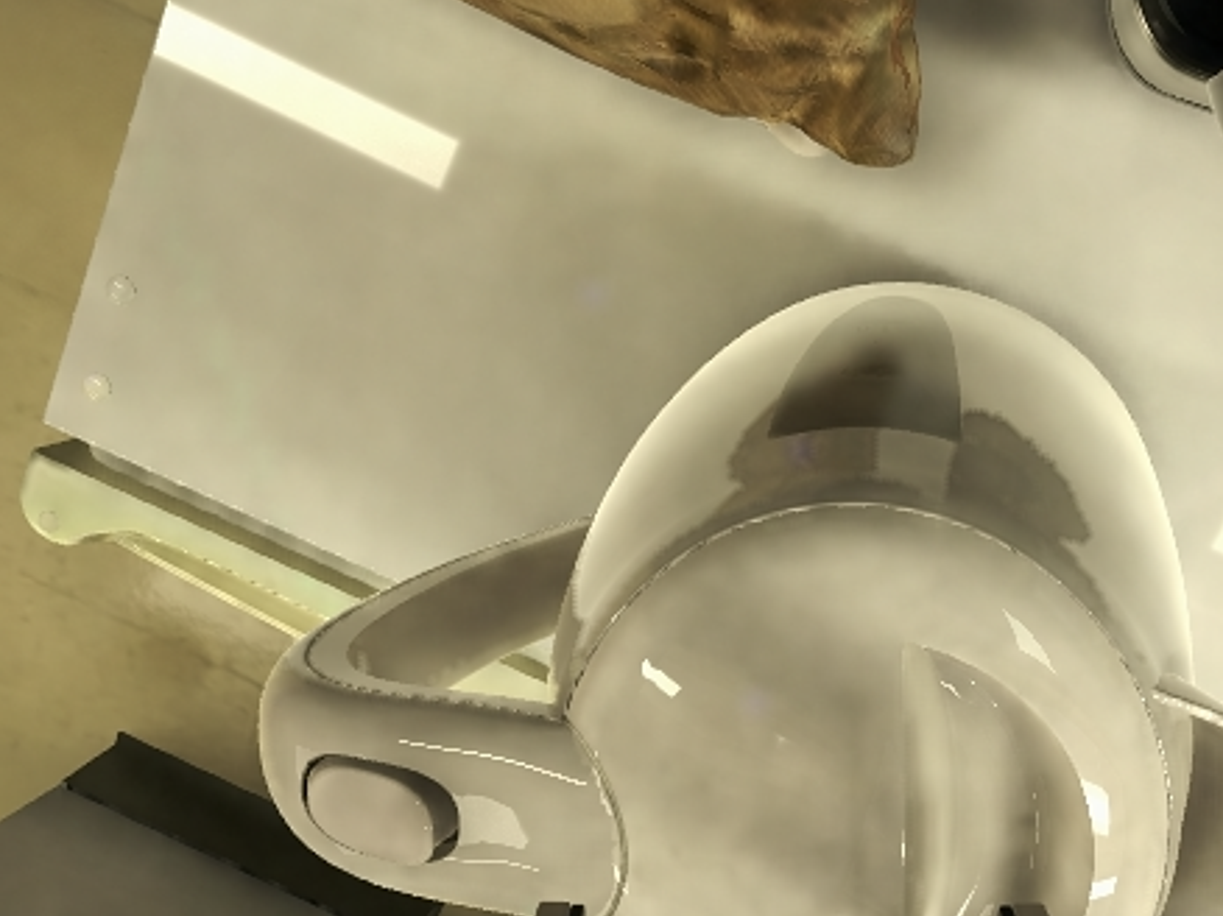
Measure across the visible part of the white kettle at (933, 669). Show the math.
Actual size ≈ 14.4 cm
Endpoints: (518, 915), (1172, 528)
Size in pixels = √((1172 − 518)² + (915 − 528)²) = 760 px
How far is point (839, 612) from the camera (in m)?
0.203
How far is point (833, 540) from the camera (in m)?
0.207
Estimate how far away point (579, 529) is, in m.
0.371
